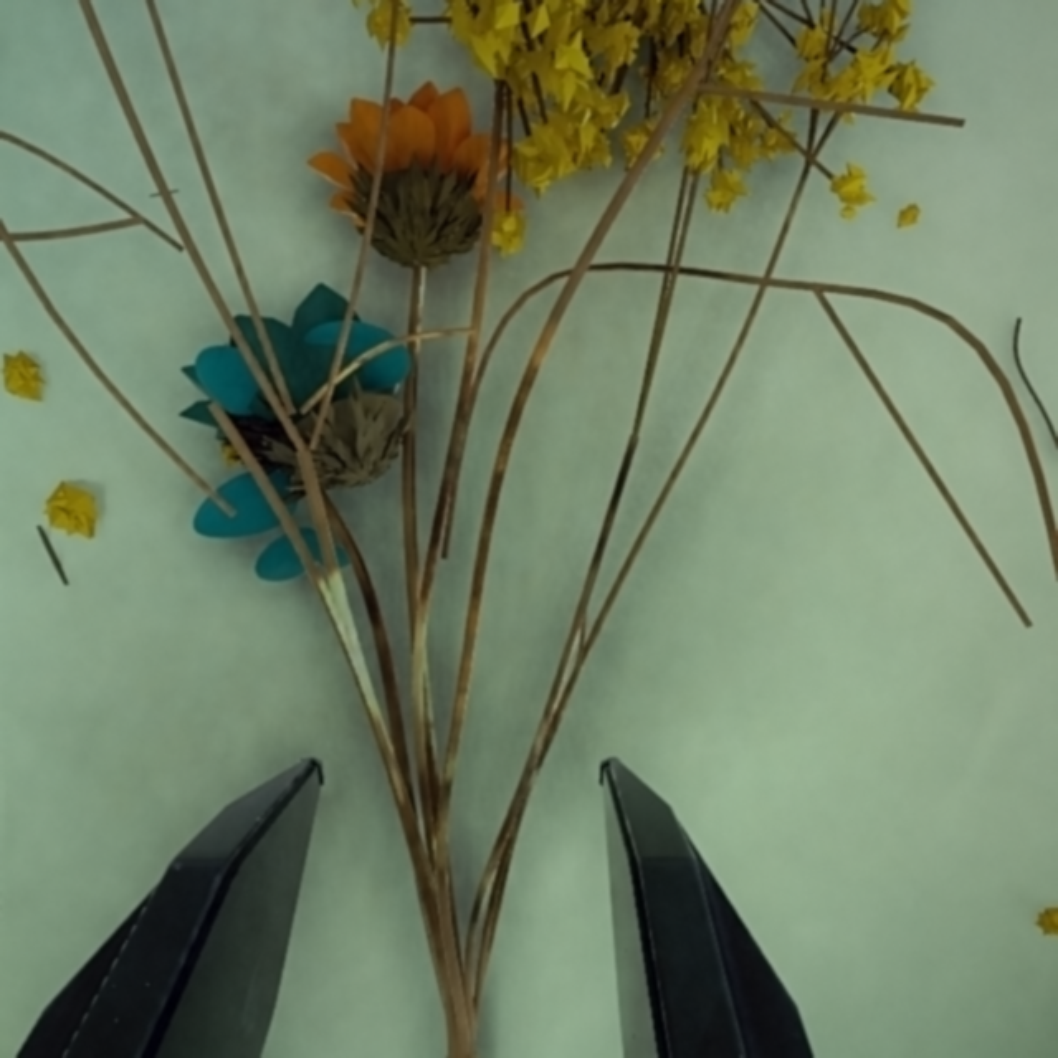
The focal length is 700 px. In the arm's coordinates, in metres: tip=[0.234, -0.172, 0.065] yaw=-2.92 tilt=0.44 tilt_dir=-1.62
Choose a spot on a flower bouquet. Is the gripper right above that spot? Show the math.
Flower bouquet: pixel (440, 176)
Going straight down, the gripper lands at: (467, 720)
Gap right in the picture ≈ -0.005 m
Gap up in the picture ≈ 0.087 m
Picture right, in the arm's axes = (cos(yaw), sin(yaw)) = (cos(-2.92), sin(-2.92)) = (-0.976, -0.220)
Picture up, in the arm's axes = (-sin(yaw), cos(yaw)) = (0.220, -0.976)
Move = gap right · picture right + gap up · picture up = -0.005 · (-0.976, -0.220) + 0.087 · (0.220, -0.976) = (0.024, -0.084) m
Target = tip + move = (0.234, -0.172) + (0.024, -0.084) = (0.258, -0.256) m
Length of the move = √(0.024² + (-0.084)²) = 0.087 m
Lined up (within 0.02 m)? 0.087 ≥ 0.02, so no
